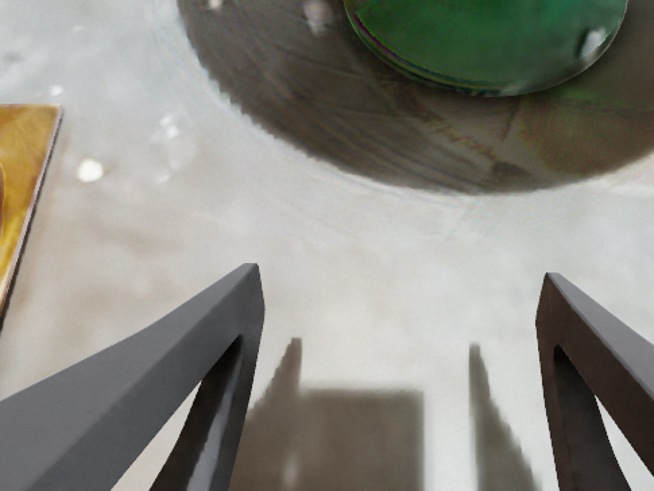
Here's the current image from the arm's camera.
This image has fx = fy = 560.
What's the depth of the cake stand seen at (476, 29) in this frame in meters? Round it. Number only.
0.24

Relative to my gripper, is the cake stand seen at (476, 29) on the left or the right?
right

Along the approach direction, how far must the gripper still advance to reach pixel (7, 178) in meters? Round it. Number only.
0.10

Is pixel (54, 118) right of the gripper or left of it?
left

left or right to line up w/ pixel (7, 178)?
left

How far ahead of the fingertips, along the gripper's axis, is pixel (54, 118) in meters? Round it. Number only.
0.13

